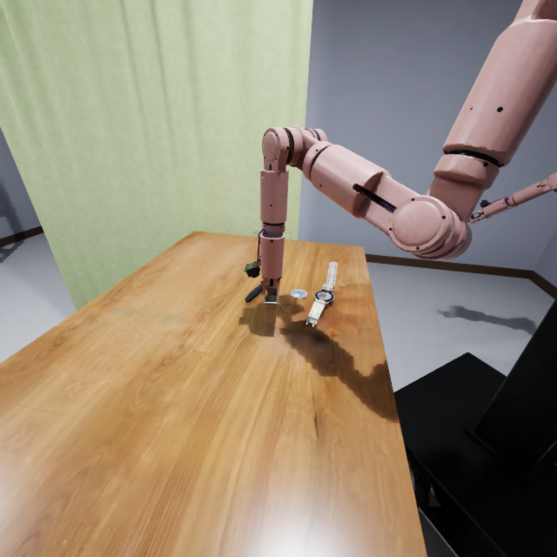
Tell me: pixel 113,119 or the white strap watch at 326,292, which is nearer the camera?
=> the white strap watch at 326,292
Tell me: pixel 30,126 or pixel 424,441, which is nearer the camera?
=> pixel 424,441
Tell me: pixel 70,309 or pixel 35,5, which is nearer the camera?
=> pixel 35,5
